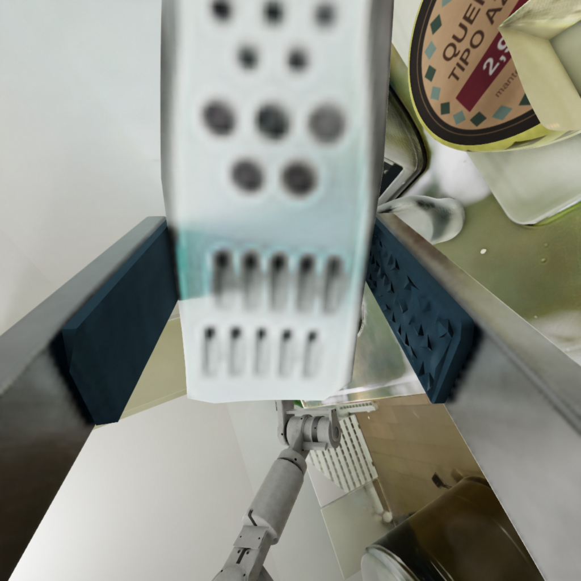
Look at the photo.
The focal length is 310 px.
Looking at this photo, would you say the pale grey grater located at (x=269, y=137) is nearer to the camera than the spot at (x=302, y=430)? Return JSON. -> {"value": true}
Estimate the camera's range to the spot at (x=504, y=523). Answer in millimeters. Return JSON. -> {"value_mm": 1337}
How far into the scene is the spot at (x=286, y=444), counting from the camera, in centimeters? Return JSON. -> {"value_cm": 74}
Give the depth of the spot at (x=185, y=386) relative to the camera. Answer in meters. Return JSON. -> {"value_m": 1.33}
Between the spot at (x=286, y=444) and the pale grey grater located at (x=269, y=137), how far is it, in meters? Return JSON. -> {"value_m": 0.78}
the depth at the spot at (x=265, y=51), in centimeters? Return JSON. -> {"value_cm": 7}
